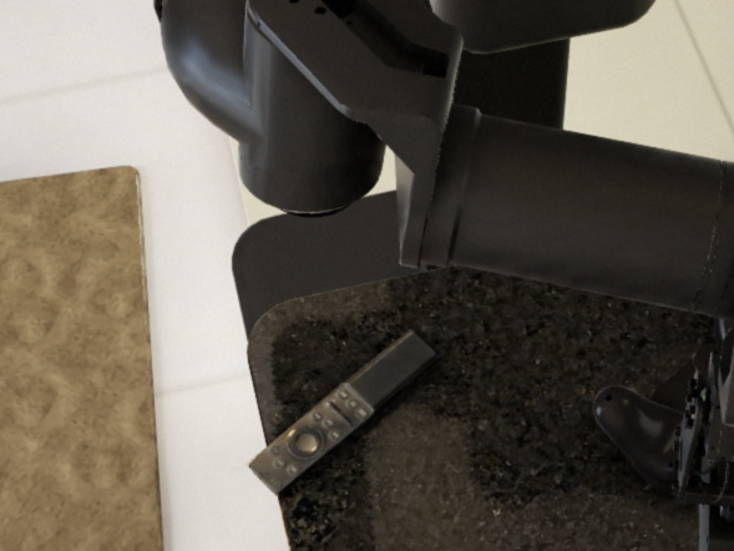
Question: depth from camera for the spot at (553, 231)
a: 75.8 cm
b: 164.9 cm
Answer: a: 75.8 cm

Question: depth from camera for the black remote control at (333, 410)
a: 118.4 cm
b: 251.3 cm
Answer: a: 118.4 cm

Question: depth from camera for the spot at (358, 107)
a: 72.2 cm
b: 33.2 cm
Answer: a: 72.2 cm

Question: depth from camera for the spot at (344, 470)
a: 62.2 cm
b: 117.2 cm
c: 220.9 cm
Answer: b: 117.2 cm

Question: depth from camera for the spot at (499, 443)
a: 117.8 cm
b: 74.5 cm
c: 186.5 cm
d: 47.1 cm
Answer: a: 117.8 cm

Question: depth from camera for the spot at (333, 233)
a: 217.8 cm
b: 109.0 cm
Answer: a: 217.8 cm

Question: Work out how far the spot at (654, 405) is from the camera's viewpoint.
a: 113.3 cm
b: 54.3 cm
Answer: a: 113.3 cm

